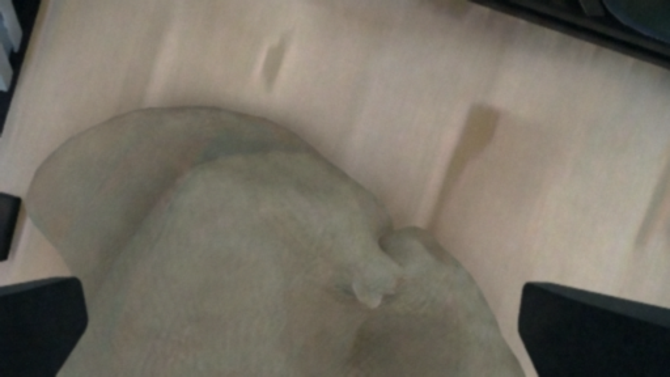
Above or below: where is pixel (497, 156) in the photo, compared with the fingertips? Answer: above
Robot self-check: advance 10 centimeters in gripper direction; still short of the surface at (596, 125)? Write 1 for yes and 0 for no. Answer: 1
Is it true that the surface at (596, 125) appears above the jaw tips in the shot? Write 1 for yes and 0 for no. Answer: 1
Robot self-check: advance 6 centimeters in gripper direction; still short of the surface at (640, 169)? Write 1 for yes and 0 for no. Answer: 1
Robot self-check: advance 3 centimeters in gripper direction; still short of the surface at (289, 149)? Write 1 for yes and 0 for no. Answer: 1
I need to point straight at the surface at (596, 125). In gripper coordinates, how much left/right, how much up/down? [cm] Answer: right by 12.4, up by 1.3
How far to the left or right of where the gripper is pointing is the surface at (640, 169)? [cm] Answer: right by 14.5
